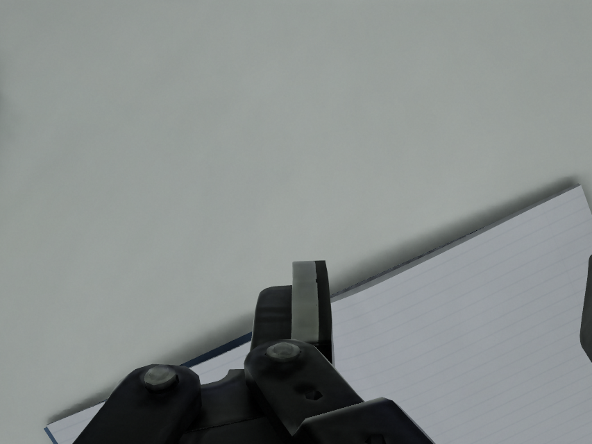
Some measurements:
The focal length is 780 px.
The point at <578, 429> or the point at <404, 64>: which one is nearer the camera?

I'd say the point at <404, 64>.

Find the distance between the point at <444, 313> and the point at <578, 429>. Give it in centimetres. No need to be exact.

Roughly 13 centimetres in a straight line.

Checking: how far is the point at <194, 395> from the point at <420, 10> in centimetres? No need to be exact.

My estimate is 35 centimetres.

For this image, determine the depth of the point at <507, 330>. Give it in centimetres. No need to be exact.

Depth: 47 centimetres.

